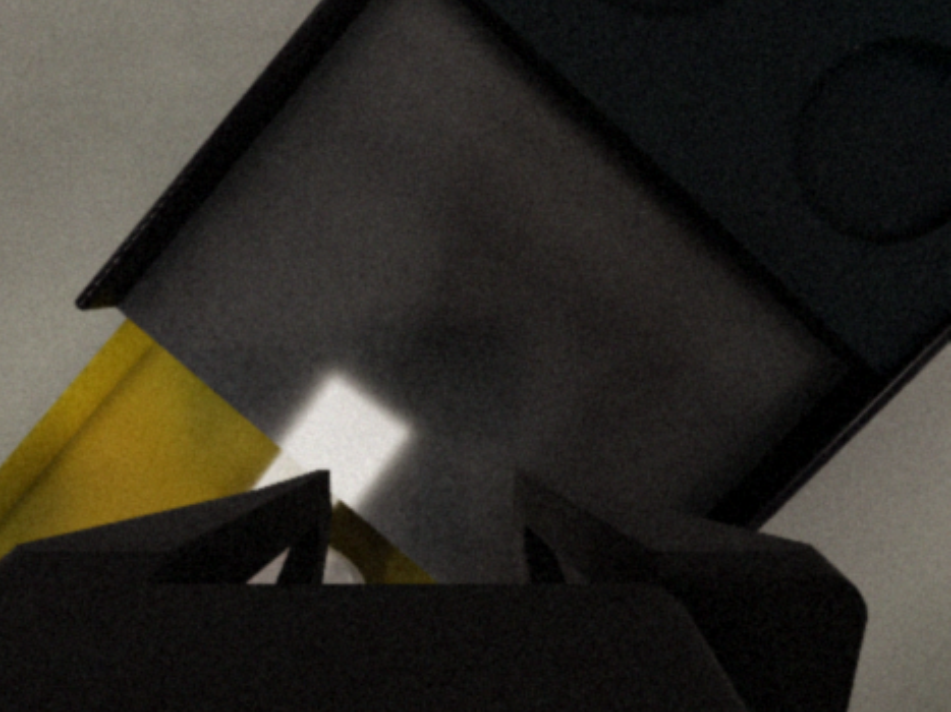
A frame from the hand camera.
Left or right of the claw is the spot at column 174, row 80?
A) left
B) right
A)

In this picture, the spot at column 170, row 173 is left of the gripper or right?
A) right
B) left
B)

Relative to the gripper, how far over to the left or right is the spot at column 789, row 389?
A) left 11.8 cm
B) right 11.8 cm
B)

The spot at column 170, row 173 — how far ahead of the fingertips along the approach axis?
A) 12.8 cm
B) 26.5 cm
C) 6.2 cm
A)

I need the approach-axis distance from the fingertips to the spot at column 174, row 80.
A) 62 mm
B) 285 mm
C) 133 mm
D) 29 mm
C)

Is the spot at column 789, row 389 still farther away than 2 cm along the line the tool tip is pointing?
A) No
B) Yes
B)

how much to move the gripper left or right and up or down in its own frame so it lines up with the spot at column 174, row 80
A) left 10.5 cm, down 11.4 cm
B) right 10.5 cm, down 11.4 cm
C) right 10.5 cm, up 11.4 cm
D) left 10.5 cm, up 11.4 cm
D)

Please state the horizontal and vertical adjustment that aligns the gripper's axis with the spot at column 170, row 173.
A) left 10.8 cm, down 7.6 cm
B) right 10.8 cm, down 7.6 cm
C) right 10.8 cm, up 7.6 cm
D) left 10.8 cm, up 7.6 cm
D)

